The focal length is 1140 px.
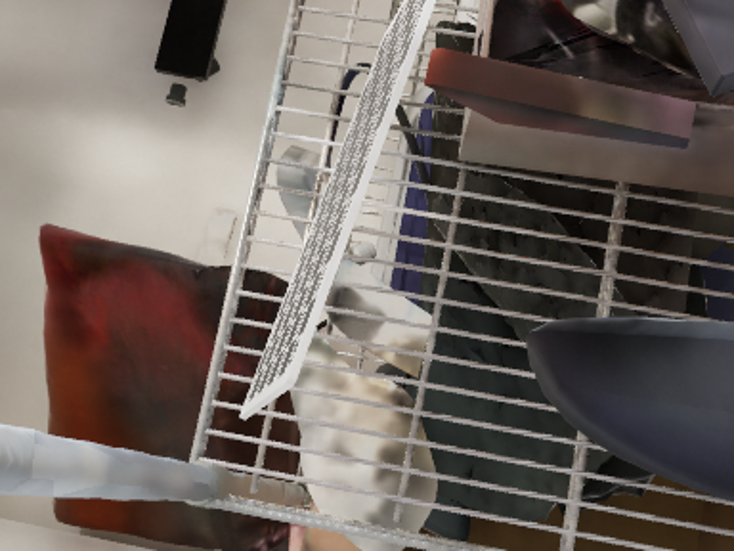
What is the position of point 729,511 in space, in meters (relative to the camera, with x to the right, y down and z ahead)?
(0.383, 0.250, 1.199)

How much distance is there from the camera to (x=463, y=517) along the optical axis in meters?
1.029

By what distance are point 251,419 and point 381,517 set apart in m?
0.464

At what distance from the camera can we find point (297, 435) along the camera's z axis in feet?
4.628

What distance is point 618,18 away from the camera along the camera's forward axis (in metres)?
0.619

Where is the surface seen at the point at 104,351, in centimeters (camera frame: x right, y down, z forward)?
(-28.3, 8.1, 122.9)

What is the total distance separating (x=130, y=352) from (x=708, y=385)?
2.692 ft

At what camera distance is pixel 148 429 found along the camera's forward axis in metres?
1.296

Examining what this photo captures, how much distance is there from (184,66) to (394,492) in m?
0.848

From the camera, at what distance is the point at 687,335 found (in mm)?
514

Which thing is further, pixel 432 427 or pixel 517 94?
pixel 432 427

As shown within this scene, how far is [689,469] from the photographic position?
1.985ft

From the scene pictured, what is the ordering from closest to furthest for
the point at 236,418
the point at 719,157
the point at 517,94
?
the point at 517,94 < the point at 719,157 < the point at 236,418

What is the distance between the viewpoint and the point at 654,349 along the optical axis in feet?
1.745

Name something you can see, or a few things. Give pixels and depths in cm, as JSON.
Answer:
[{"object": "calibration board", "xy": [381, 88], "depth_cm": 67.3}, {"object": "reddish-brown box", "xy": [497, 92], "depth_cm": 59.1}]

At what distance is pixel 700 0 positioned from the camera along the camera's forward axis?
0.549m

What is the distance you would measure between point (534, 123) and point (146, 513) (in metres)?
0.931

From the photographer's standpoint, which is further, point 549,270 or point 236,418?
point 236,418
